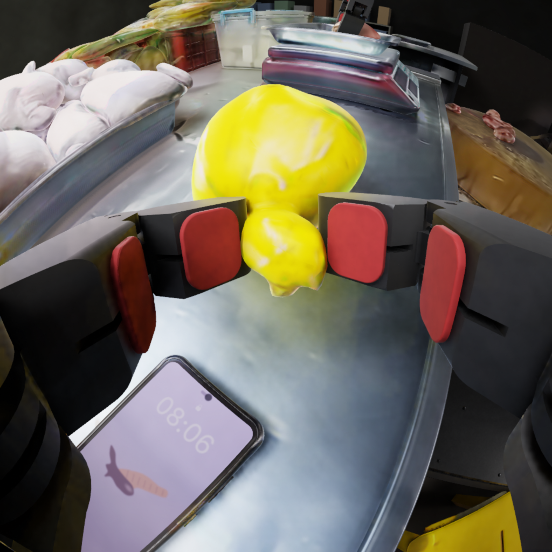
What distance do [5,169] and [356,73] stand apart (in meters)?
0.533

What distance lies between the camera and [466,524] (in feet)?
1.262

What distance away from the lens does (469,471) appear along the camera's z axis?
1.441 feet

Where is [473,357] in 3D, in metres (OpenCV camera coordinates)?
(0.053, 0.022, 0.061)

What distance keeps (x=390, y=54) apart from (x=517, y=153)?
1.645ft

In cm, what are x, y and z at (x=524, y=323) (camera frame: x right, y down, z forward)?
(5.7, 1.1, 4.7)

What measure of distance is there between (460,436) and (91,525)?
71.0cm

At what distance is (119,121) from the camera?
277mm

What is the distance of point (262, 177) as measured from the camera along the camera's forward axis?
0.137m

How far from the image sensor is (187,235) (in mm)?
111

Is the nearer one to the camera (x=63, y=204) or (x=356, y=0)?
(x=63, y=204)

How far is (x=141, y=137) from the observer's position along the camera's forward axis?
1.100 ft

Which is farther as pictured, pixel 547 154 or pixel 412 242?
pixel 547 154

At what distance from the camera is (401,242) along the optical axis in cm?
11.1

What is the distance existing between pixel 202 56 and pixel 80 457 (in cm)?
103.1

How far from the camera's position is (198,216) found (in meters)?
0.112

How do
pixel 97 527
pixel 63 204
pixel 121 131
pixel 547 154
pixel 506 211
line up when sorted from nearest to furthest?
1. pixel 97 527
2. pixel 63 204
3. pixel 121 131
4. pixel 506 211
5. pixel 547 154
